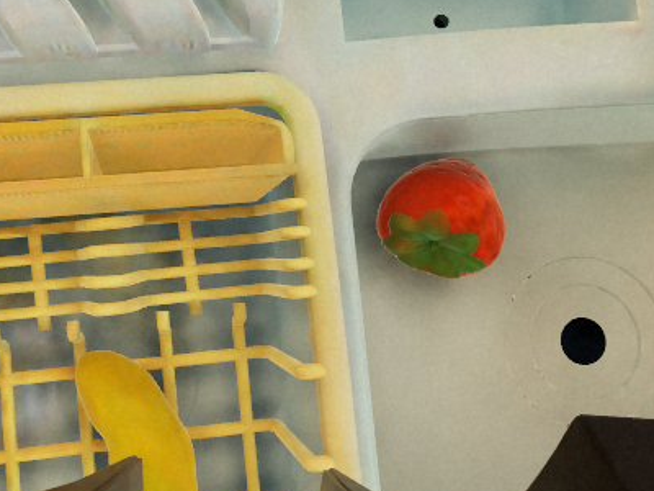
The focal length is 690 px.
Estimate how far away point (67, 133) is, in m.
0.188
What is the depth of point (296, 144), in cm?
19.1
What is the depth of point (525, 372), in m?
0.260
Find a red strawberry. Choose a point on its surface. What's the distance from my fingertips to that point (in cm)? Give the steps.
Where the fingertips would meet: pixel (232, 478), depth ~ 15.6 cm
Red strawberry: pixel (443, 210), depth ~ 22.0 cm
Ahead = object depth - fingertip depth = 22.0 - 15.6 = 6.4 cm
Right of the fingertips ~ 6.6 cm
Down from the fingertips ~ -5.9 cm
Distance = sqrt(ahead**2 + right**2 + down**2) = sqrt(6.4**2 + 6.6**2 + (-5.9)**2) = 10.9 cm
